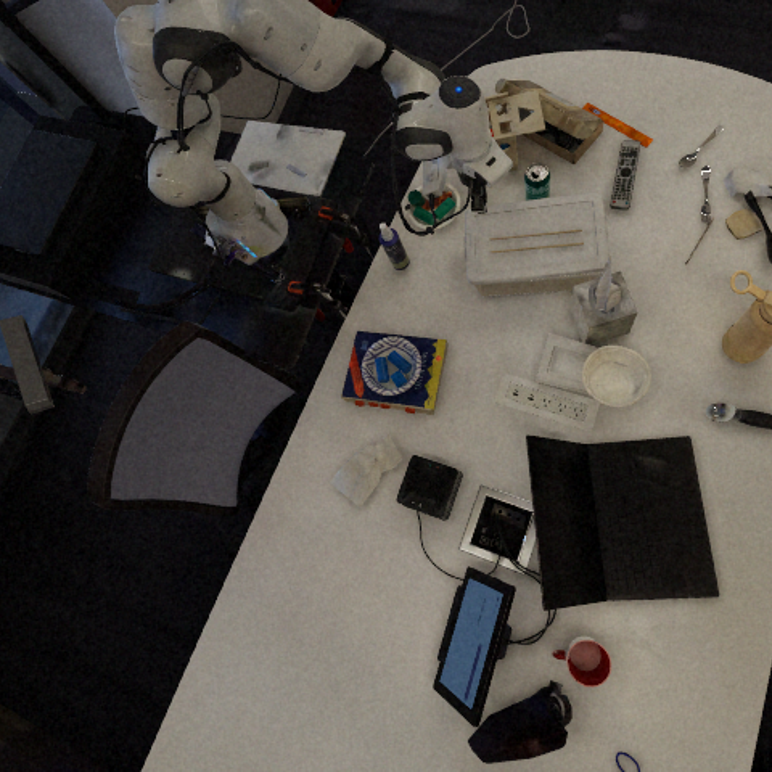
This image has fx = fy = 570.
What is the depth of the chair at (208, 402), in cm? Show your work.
Physical span ≈ 44.2 cm
Edges: (160, 509), (235, 344)
Apparent span = √((235 - 160)² + (509 - 344)²) = 181 px
Distance = focal length · physical span / apparent span = 570 · 44.2 / 181 = 139.2 cm
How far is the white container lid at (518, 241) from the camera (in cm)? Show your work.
Physical span ≈ 33.6 cm
Edges: (465, 248), (607, 230)
Apparent span = √((607 - 465)² + (248 - 230)²) = 143 px
Distance = focal length · physical span / apparent span = 570 · 33.6 / 143 = 133.9 cm
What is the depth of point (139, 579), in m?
2.262
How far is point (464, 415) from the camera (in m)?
1.425
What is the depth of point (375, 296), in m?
1.562
